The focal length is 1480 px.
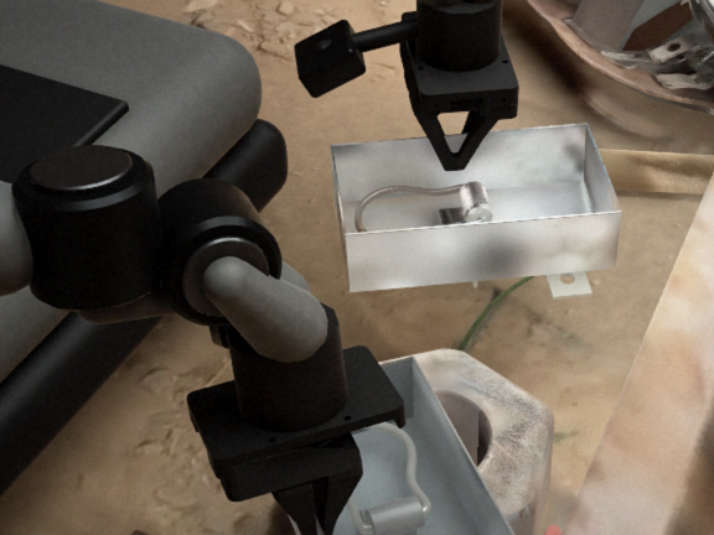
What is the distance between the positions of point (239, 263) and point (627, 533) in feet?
0.845

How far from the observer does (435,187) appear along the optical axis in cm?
107.8

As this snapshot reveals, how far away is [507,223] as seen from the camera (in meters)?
0.980

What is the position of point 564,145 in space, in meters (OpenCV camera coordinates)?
(0.150, -0.088, 1.066)

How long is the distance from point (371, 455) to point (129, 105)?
322mm

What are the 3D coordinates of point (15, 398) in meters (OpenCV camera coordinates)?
(-0.221, 0.085, 0.963)

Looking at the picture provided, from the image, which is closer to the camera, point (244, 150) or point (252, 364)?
point (252, 364)

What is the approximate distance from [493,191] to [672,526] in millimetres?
610

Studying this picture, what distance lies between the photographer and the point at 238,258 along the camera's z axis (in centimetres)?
68.7

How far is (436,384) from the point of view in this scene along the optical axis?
1.009 m

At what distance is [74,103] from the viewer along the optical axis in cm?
104.5

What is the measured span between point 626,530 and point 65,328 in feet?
1.948

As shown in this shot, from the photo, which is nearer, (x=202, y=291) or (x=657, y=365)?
(x=657, y=365)

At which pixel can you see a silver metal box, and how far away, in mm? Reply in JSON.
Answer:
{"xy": [450, 230], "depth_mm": 978}

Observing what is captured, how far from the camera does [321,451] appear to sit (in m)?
0.754

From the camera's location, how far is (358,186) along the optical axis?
3.507ft

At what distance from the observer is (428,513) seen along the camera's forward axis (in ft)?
2.737
